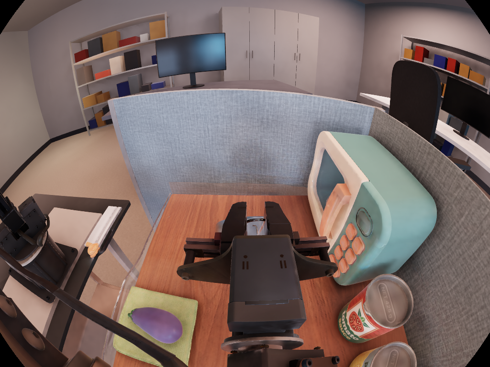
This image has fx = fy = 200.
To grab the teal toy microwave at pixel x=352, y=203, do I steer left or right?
right

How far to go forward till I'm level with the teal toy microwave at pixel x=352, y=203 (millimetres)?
36 millimeters

